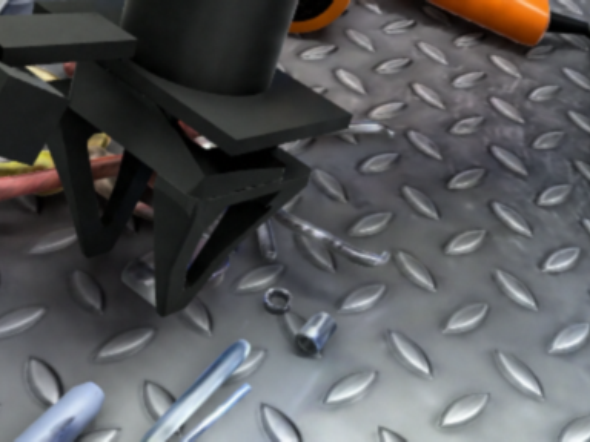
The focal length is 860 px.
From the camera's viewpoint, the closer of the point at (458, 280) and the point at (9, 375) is the point at (9, 375).
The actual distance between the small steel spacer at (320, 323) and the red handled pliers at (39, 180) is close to 14 cm.
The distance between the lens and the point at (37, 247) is 38 cm.
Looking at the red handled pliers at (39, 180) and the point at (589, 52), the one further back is the point at (589, 52).
